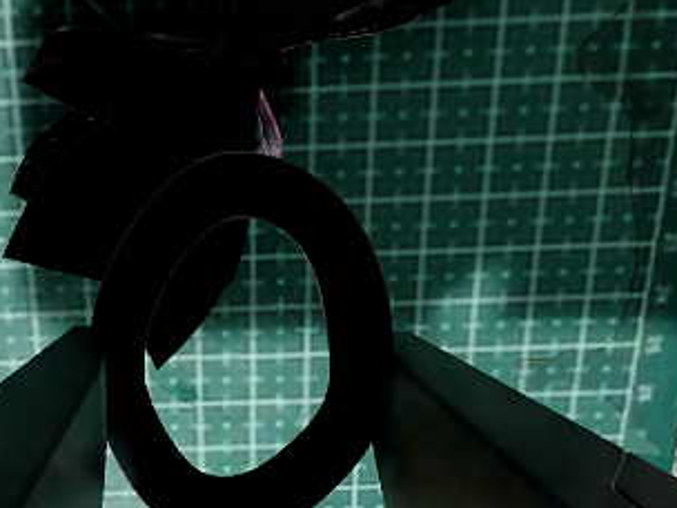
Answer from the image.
Between the spot at (673, 284) and the black hair elastic near (355, 364), the one lying at greater depth is the spot at (673, 284).
Between the spot at (375, 50) and the spot at (172, 119), the lens is nearest to the spot at (172, 119).
The spot at (116, 41) is at a depth of 143 millimetres.
Judging by eye, the spot at (248, 88) is 138 millimetres from the camera.
